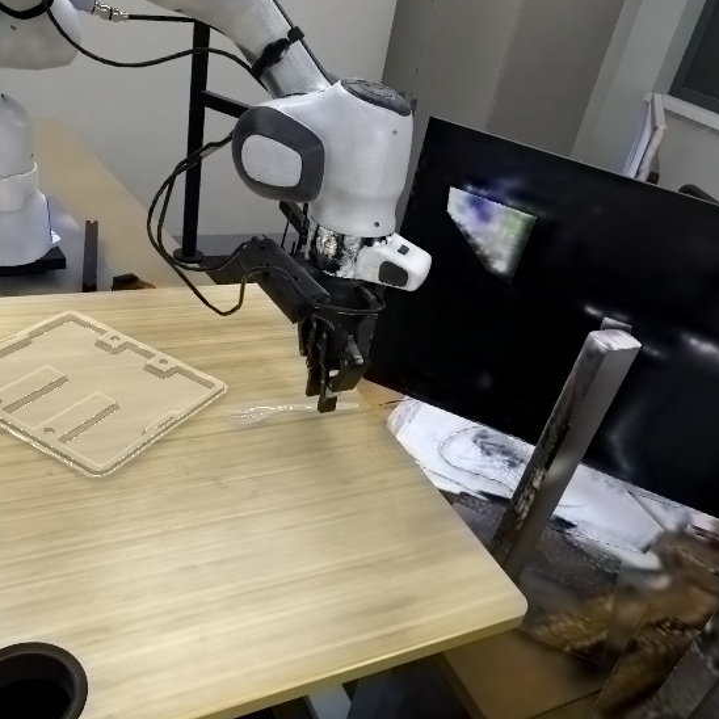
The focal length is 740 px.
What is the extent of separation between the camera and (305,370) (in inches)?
38.89

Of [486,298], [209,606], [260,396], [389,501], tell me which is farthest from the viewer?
[260,396]

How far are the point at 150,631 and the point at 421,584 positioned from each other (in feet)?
0.846

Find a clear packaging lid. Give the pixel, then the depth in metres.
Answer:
[125,389], 0.875 metres

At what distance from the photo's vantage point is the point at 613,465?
0.897 m

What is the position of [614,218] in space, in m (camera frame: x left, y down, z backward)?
(-0.260, -0.143, -0.779)

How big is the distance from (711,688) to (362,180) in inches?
25.18

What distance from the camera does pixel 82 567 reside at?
64.2cm

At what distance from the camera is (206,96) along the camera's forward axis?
1.254 meters

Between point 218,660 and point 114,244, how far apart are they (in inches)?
39.75

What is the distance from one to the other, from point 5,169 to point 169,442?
1.855 ft

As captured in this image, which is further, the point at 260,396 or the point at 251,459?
the point at 260,396

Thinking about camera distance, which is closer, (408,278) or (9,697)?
(9,697)

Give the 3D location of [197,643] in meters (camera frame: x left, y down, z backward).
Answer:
(0.135, 0.237, -0.600)

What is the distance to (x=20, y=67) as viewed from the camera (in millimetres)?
1059

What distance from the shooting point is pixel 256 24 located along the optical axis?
2.635 ft

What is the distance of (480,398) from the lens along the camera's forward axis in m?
0.918

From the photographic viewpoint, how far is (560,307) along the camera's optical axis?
32.59 inches
